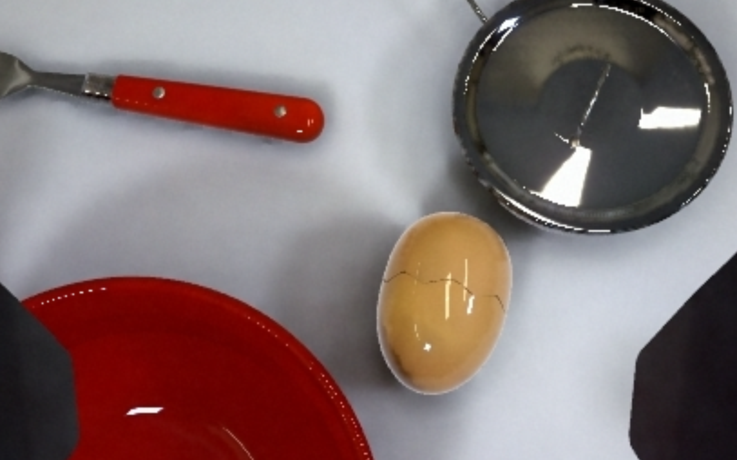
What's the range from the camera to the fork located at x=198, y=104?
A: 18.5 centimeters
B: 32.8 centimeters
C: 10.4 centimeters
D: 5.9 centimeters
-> B
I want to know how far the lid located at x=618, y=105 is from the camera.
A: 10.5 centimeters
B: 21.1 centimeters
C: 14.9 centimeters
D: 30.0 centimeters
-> D
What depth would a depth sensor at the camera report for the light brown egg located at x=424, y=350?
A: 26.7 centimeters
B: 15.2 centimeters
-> A
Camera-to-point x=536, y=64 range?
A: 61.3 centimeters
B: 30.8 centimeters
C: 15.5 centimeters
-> B
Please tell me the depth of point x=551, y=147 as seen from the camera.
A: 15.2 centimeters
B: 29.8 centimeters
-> B
